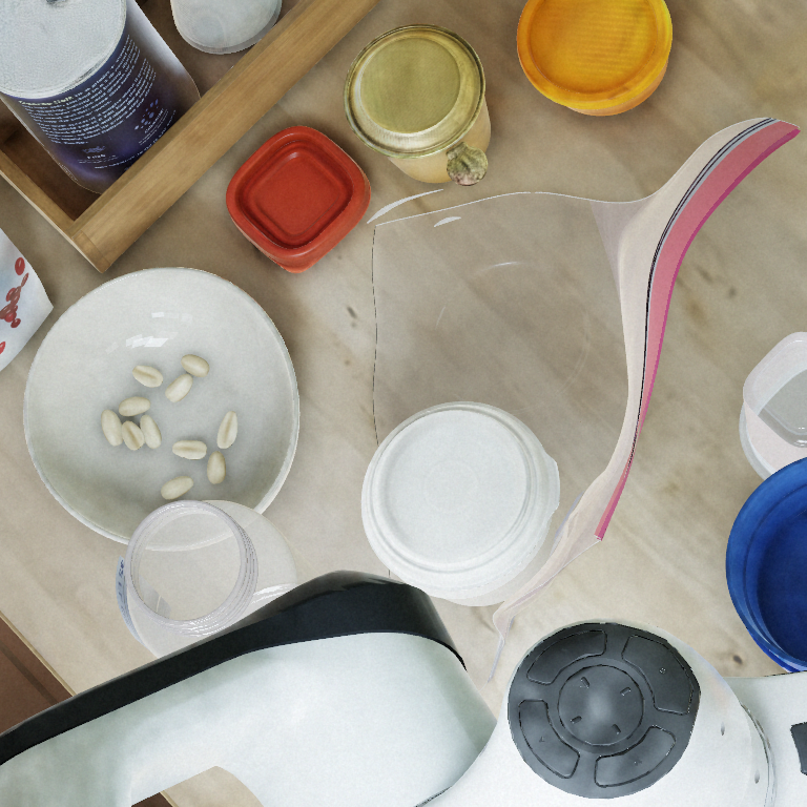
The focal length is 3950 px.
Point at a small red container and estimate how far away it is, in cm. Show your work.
Location: (277, 193)
Endpoints: (251, 242), (343, 150)
Size in the image = √((343 - 251)² + (242 - 150)²) = 130 px
Physical size ≈ 6.8 cm
Depth = focal length × physical size / size in the image = 3950 × 6.8 / 130 = 206.6 cm
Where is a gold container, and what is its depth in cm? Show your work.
Location: (439, 92)
Endpoints: (411, 177), (424, 23)
Size in the image = √((424 - 411)² + (177 - 23)²) = 155 px
Physical size ≈ 8.1 cm
Depth = focal length × physical size / size in the image = 3950 × 8.1 / 155 = 206.4 cm
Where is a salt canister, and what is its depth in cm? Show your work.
Location: (151, 86)
Endpoints: (38, 143), (161, 37)
Size in the image = √((161 - 38)² + (143 - 37)²) = 162 px
Physical size ≈ 8.4 cm
Depth = focal length × physical size / size in the image = 3950 × 8.4 / 162 = 204.8 cm
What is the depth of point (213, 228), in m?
2.088
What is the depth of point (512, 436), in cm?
191.2
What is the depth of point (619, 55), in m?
2.021
